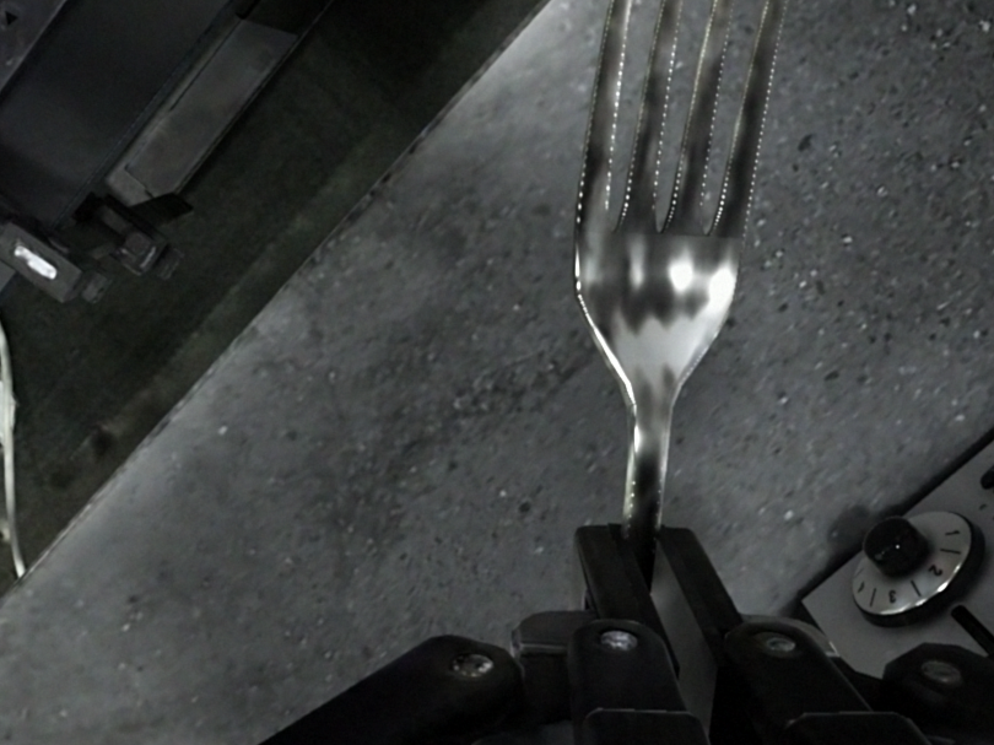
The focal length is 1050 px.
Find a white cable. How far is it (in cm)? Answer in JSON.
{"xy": [19, 557], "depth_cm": 145.2}
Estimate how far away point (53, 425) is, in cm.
139.6
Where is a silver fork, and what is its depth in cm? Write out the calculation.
Position in the image: (692, 277)
Edges: (575, 212), (744, 243)
Apparent size = √((744 − 575)² + (243 − 212)²) = 172 px
Actual size ≈ 2.6 cm
Depth = focal length × actual size / apparent size = 1050 × 2.6 / 172 = 15.9 cm
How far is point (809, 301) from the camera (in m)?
0.396
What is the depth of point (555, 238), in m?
0.385
